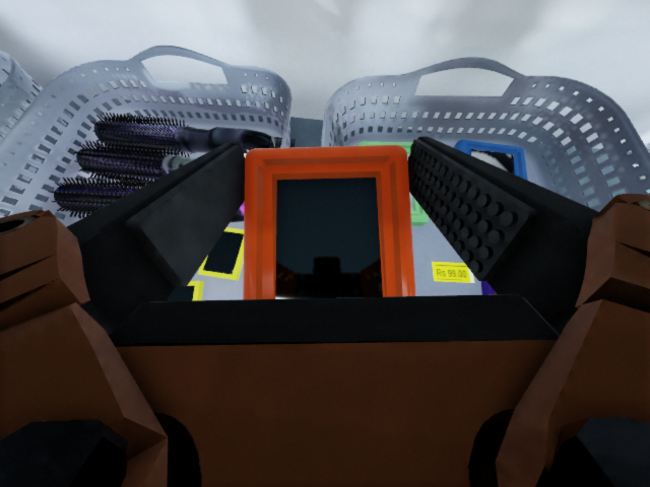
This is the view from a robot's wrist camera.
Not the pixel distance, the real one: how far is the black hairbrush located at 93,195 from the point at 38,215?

about 254 mm

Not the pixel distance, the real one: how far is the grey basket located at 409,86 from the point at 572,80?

about 146 mm

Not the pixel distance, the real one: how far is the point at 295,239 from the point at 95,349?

about 73 mm

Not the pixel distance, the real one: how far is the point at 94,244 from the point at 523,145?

about 359 mm

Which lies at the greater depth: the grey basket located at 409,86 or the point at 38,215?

the grey basket located at 409,86

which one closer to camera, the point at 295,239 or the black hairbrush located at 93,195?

the point at 295,239

